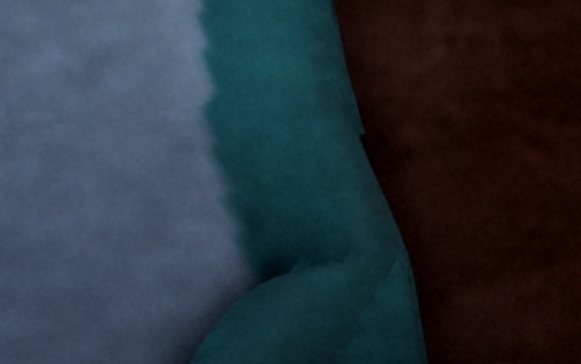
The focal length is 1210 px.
ok so point (451,13) and point (358,182), which one is further away from the camera in this shot
Answer:
point (451,13)
Can you tell how far point (288,315) is from the camera?
Answer:
93 millimetres
Camera distance of point (444,298)?
Answer:
120 millimetres
How far is point (391,89) from where the picture was taken?
Answer:
128 millimetres
